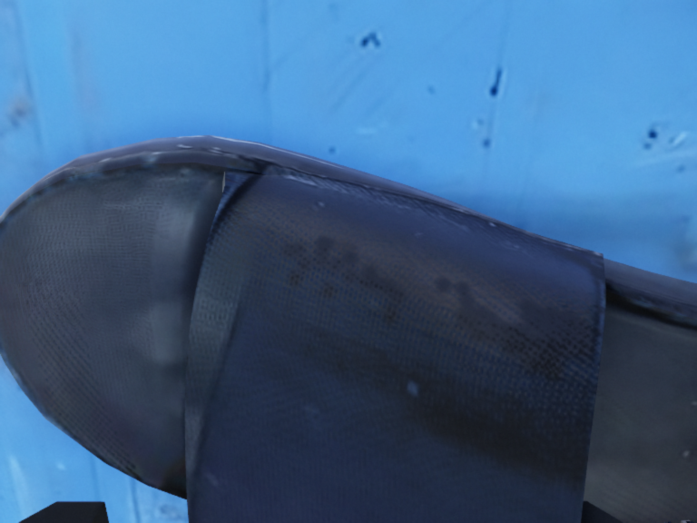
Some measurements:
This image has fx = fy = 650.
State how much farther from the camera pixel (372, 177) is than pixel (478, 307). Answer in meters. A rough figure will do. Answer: That's about 0.04 m.
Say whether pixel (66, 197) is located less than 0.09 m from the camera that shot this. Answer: No.
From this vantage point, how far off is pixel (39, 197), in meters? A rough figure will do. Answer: 0.15 m.
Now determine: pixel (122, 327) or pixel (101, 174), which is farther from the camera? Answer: Pixel (122, 327) sits farther back.
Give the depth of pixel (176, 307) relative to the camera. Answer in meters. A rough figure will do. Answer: Its depth is about 0.16 m.
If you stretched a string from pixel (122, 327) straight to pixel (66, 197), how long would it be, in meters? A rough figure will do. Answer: The distance is about 0.04 m.
